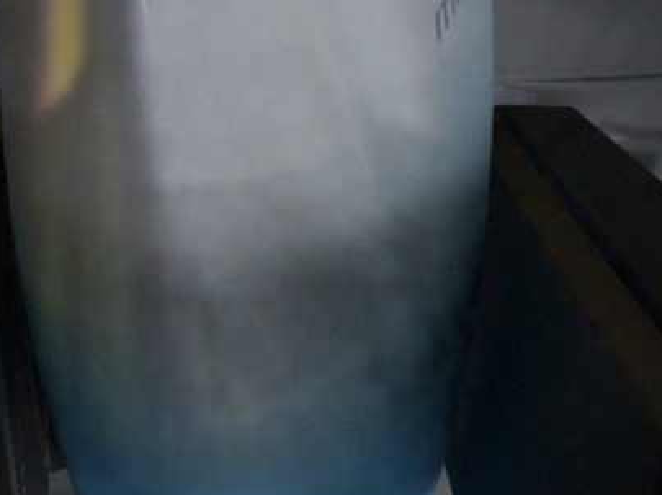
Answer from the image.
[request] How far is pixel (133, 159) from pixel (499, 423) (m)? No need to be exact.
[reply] Estimated: 0.04 m.
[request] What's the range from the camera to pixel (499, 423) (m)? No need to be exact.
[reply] Close to 0.06 m.
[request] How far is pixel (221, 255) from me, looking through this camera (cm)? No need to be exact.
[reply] Depth: 3 cm.
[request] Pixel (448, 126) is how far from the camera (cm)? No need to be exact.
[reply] Looks like 4 cm.
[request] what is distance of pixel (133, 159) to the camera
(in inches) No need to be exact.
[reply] It's about 1 in away.
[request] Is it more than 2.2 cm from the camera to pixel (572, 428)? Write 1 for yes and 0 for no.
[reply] 1
